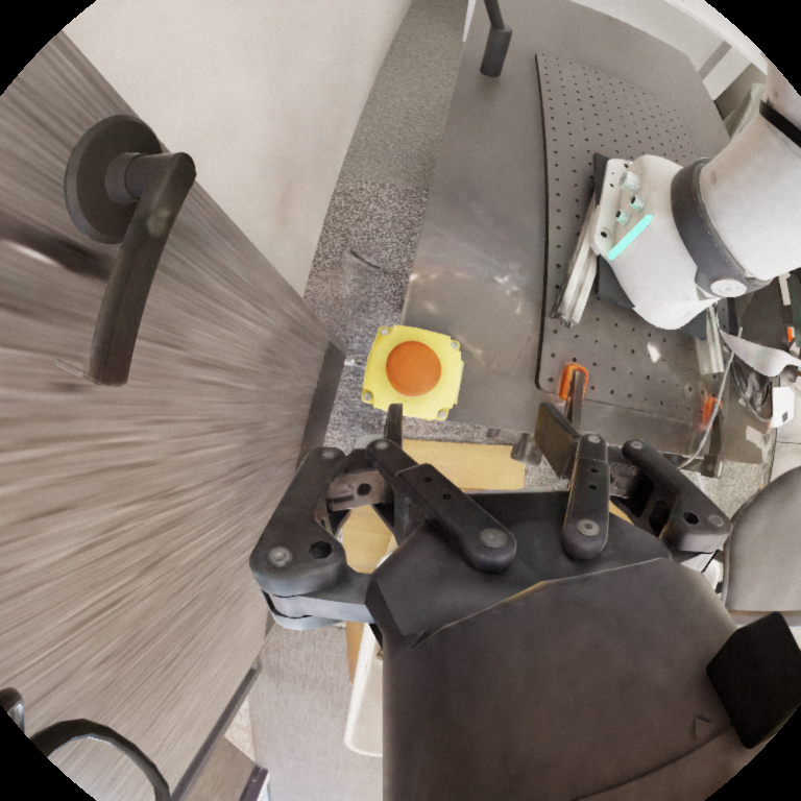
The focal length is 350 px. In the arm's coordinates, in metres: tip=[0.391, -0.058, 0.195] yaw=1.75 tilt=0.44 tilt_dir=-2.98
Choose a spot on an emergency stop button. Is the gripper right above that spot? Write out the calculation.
Emergency stop button: pixel (405, 375)
Going straight down, the gripper lands at: (444, 412)
Offset right in the image ≈ -0.033 m
Offset up in the image ≈ 0.026 m
Image right, in the arm's axes = (cos(yaw), sin(yaw)) = (cos(1.75), sin(1.75)) = (-0.178, 0.984)
Image up, in the arm's axes = (-sin(yaw), cos(yaw)) = (-0.984, -0.178)
Move = offset right · image right + offset up · image up = -0.033 · (-0.178, 0.984) + 0.026 · (-0.984, -0.178) = (-0.020, -0.037) m
Target = tip + move = (0.391, -0.058) + (-0.020, -0.037) = (0.371, -0.095) m
Distance to move = √((-0.020)² + (-0.037)²) = 0.042 m
Lined up (within 0.02 m)? 0.042 ≥ 0.02, so no
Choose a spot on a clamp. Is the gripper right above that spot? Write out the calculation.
Clamp: pixel (578, 392)
Going straight down, the gripper lands at: (444, 412)
Offset right in the image ≈ 0.134 m
Offset up in the image ≈ 0.018 m
Image right, in the arm's axes = (cos(yaw), sin(yaw)) = (cos(1.75), sin(1.75)) = (-0.178, 0.984)
Image up, in the arm's axes = (-sin(yaw), cos(yaw)) = (-0.984, -0.178)
Move = offset right · image right + offset up · image up = 0.134 · (-0.178, 0.984) + 0.018 · (-0.984, -0.178) = (-0.042, 0.129) m
Target = tip + move = (0.391, -0.058) + (-0.042, 0.129) = (0.349, 0.071) m
Distance to move = √((-0.042)² + 0.129²) = 0.136 m
Lined up (within 0.02 m)? 0.136 ≥ 0.02, so no
